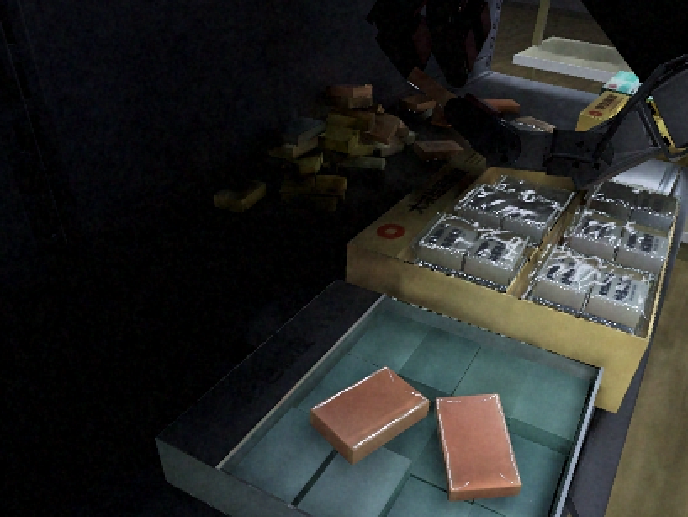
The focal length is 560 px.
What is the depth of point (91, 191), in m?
0.329
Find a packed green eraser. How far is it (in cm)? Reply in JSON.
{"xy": [550, 403], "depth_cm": 24.7}
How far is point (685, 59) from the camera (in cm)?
25.5
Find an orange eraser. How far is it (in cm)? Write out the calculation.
Pixel: (340, 415)
Edge pixels: (326, 440), (410, 384)
Span in pixels = sqrt((410 - 326)^2 + (440 - 384)^2) = 101 px
Physical span ≈ 4.3 cm
Distance from the camera = focal length * physical span / span in pixels = 560 * 4.3 / 101 = 23.8 cm
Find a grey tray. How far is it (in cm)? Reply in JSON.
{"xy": [310, 347], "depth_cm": 25.2}
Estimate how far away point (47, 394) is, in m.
0.253
